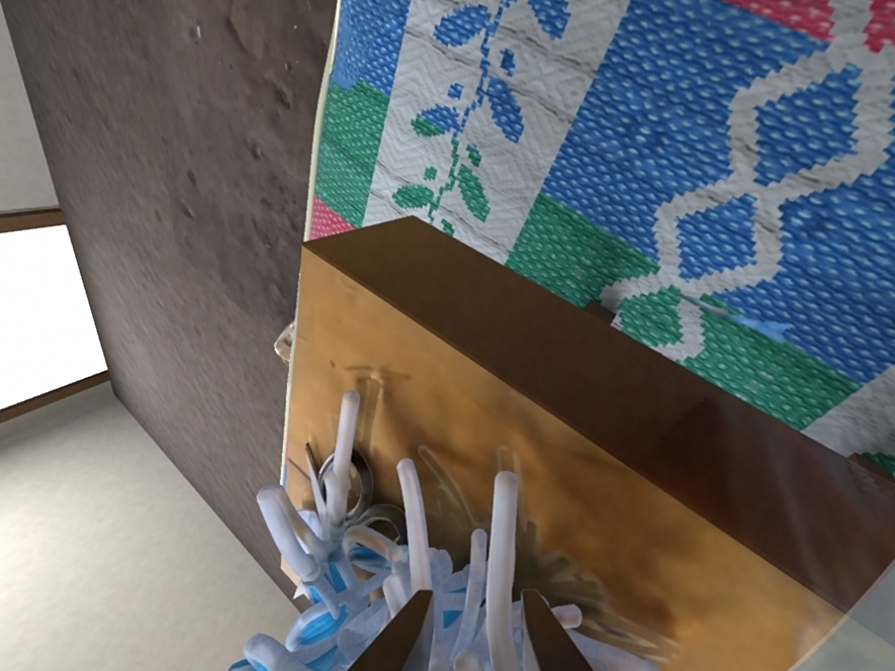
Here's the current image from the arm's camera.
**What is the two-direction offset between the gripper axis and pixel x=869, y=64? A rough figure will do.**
Shift 9 inches right and 8 inches up.

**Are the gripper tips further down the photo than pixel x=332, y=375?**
Yes.

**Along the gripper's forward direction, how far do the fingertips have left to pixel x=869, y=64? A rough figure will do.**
Looks like 6 inches.

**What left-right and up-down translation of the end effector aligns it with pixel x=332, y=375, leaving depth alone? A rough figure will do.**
Shift 3 inches left and 1 inch up.

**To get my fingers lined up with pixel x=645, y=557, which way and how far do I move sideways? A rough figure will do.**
Roughly 2 inches right.

